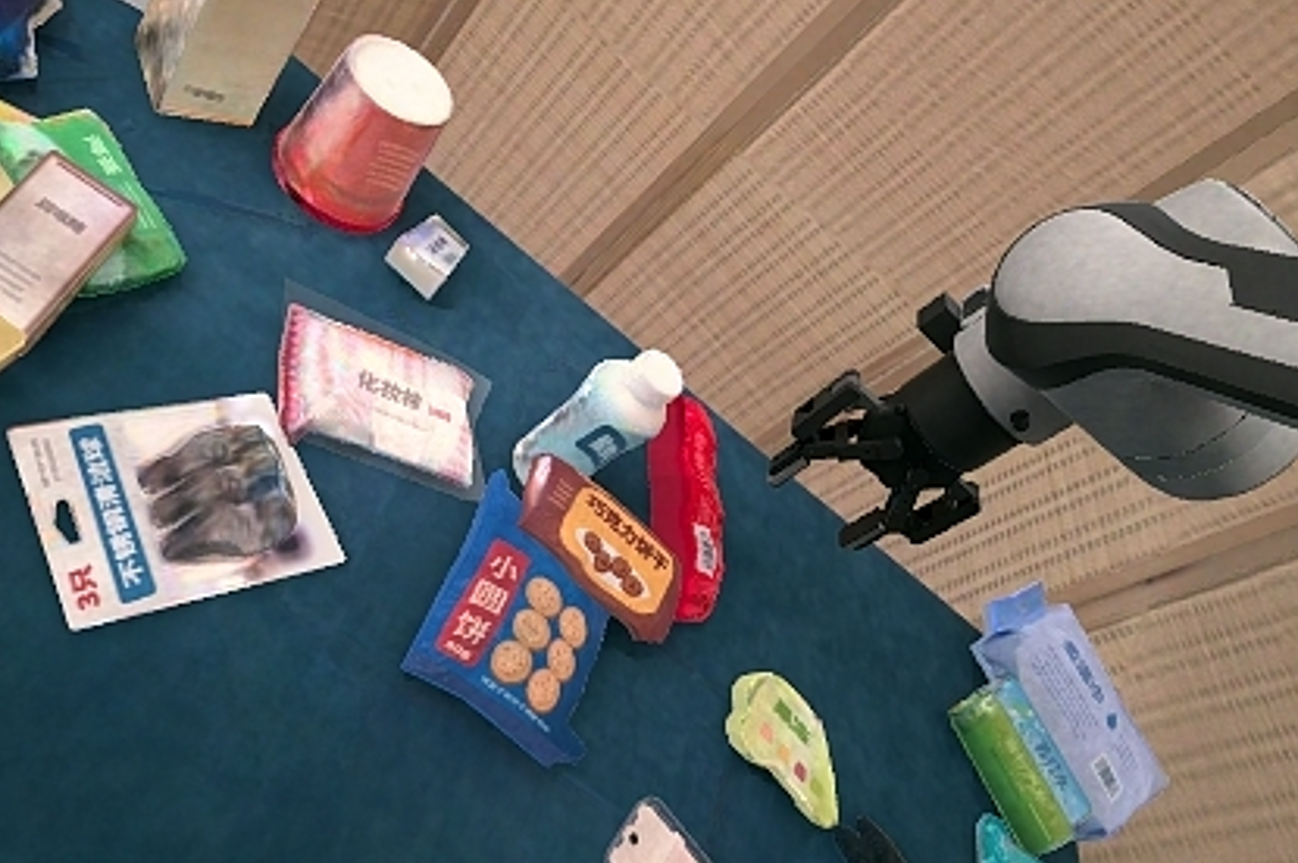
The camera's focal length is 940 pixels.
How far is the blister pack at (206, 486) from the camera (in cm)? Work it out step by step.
True size ≈ 16.0 cm
Edges: (38, 529), (299, 463)
Apparent size = √((299 − 38)² + (529 − 463)²) = 269 px
Distance from the camera = focal length × true size / apparent size = 940 × 16.0 / 269 = 55.9 cm
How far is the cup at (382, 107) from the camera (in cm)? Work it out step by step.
True size ≈ 14.9 cm
Edges: (316, 208), (419, 53)
Apparent size = √((419 − 316)² + (208 − 53)²) = 186 px
Distance from the camera = focal length × true size / apparent size = 940 × 14.9 / 186 = 75.3 cm
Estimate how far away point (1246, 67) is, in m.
1.238
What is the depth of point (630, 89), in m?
1.622
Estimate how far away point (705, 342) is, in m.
1.800
